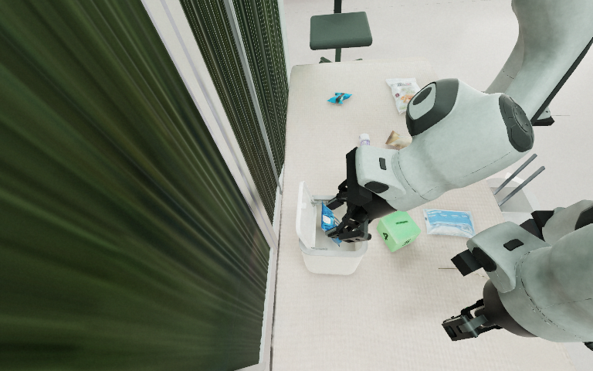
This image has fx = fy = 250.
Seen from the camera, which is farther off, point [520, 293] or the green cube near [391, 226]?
The green cube near [391, 226]
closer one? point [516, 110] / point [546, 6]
Point [516, 110]
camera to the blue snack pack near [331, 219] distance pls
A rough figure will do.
0.51 metres
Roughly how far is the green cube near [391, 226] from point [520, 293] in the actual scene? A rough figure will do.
0.37 metres
